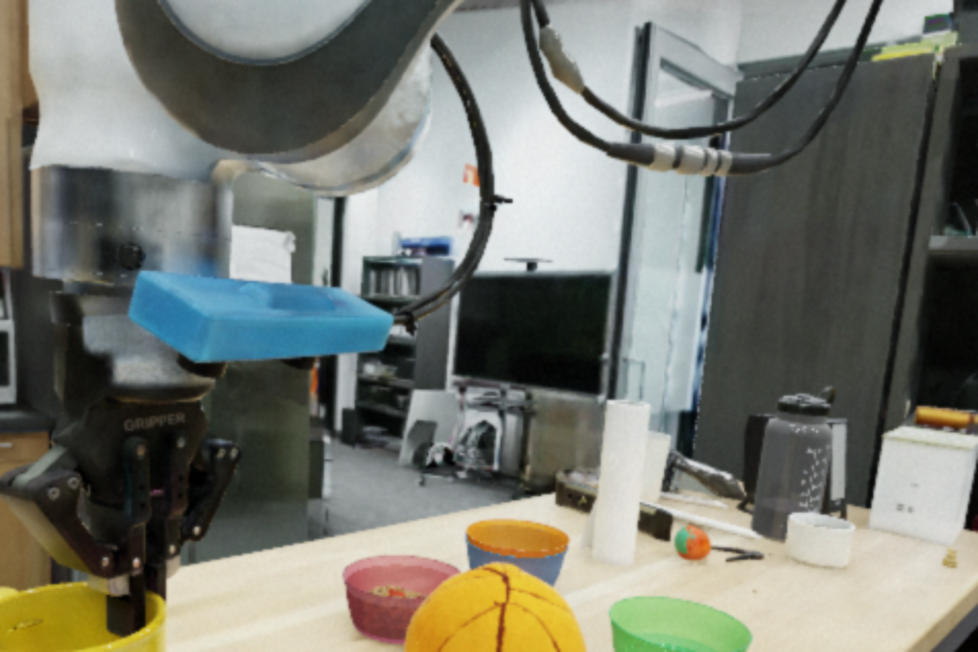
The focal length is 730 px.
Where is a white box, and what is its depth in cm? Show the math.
Location: (933, 505)
Edge pixels: (910, 539), (934, 430)
Apparent span = √((934 - 910)² + (539 - 430)²) = 112 px
Physical span ≈ 18.6 cm
Distance = focal length · physical span / apparent span = 730 · 18.6 / 112 = 121.2 cm
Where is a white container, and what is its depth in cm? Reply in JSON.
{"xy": [825, 538], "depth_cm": 95.4}
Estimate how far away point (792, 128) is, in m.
1.595
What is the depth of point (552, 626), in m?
0.509
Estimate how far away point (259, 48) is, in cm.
21.4
